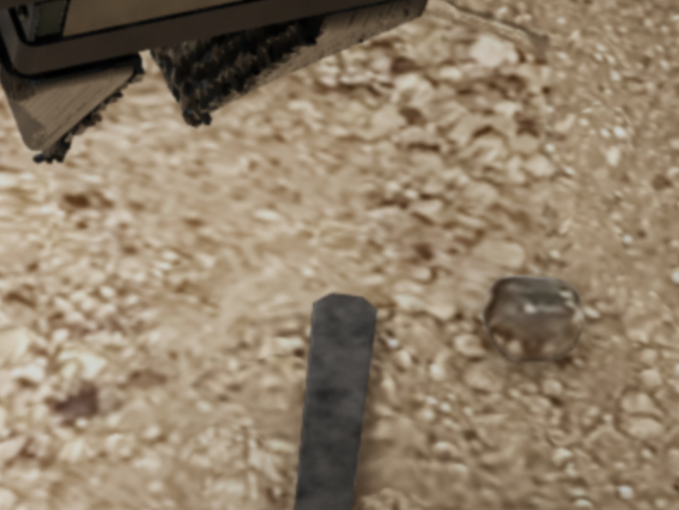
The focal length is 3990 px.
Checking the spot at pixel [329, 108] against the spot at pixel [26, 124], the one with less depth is the spot at pixel [26, 124].
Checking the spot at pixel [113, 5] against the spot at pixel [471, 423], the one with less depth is the spot at pixel [113, 5].
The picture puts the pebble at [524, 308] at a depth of 72.8 centimeters.
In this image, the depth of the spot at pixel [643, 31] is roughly 80.6 centimeters.
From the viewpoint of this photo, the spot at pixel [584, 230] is 75.6 centimeters away.
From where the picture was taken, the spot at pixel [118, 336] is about 72.7 centimeters away.
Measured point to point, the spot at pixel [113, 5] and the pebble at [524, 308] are 15.6 centimeters apart.
